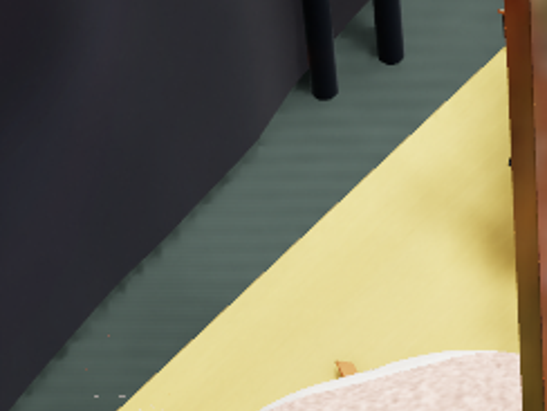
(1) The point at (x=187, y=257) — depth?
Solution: I'd estimate 3.77 meters.
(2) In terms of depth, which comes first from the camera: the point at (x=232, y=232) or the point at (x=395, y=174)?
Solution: The point at (x=395, y=174).
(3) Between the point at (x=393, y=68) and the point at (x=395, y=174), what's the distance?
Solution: Best guess: 0.99 meters.
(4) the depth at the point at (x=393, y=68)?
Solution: The camera is 3.87 meters from the point at (x=393, y=68).
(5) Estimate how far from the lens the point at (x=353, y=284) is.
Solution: It's about 2.84 meters away.
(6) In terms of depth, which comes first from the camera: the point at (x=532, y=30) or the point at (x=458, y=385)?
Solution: The point at (x=532, y=30) is closer.
